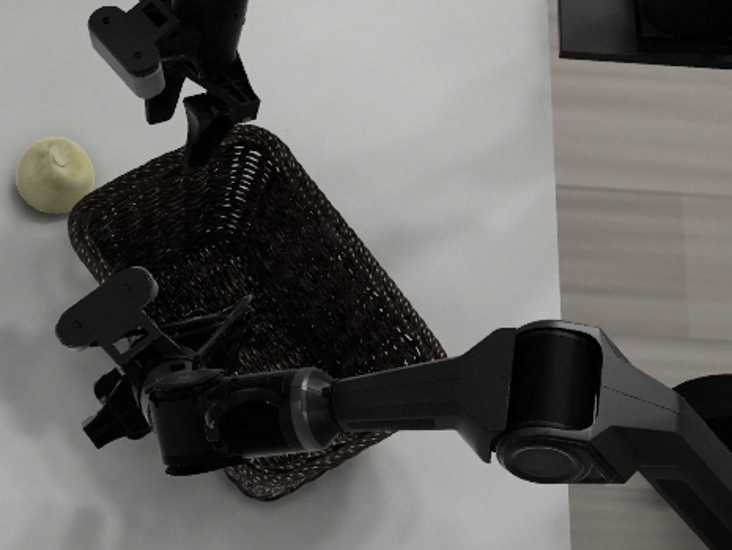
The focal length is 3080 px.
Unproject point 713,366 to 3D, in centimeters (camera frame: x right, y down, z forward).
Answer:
(38.2, 10.0, 339.9)

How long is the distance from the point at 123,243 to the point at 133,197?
4.7cm

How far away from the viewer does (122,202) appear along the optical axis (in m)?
2.429

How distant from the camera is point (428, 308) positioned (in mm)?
2521

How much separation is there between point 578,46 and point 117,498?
0.571m

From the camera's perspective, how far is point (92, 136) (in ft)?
8.435

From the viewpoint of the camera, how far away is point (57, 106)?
2.583 metres

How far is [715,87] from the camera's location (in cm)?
359.2

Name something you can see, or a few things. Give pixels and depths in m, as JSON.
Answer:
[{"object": "pale yellow dome", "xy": [68, 172], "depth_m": 2.510}]

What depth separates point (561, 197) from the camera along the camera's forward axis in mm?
3491

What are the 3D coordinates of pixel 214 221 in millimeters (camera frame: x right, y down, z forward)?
(-123, -44, 2510)

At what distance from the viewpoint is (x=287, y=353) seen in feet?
8.116

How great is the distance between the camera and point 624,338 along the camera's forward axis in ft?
11.173

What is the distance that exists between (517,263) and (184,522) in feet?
1.208
